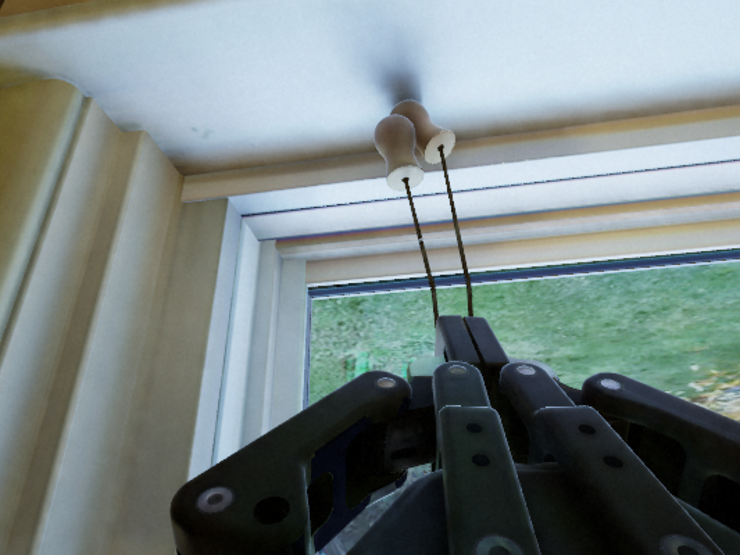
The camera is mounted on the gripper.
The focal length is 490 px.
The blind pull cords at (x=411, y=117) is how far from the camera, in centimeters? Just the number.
21.5
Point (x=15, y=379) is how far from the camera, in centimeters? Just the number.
16.7
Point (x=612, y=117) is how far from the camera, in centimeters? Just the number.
23.6
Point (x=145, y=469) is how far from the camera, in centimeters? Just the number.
19.8
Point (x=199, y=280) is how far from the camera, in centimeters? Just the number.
23.6
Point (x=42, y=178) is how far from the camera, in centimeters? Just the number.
19.1
